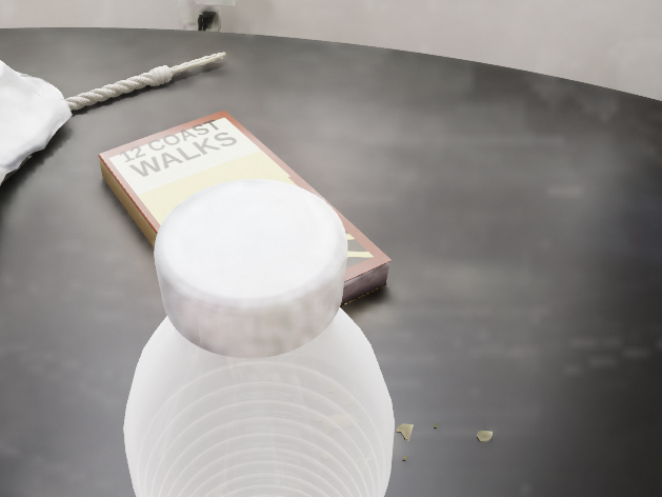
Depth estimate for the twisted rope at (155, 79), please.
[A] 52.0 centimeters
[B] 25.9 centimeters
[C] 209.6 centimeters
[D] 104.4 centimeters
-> A
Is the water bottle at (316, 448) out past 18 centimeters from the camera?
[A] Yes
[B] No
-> B
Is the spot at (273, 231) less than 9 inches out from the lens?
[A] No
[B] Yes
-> B
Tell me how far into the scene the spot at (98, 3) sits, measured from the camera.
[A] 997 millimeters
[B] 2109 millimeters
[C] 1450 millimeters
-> A
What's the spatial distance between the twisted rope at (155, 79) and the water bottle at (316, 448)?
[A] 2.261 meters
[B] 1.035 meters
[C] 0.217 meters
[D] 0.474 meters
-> D
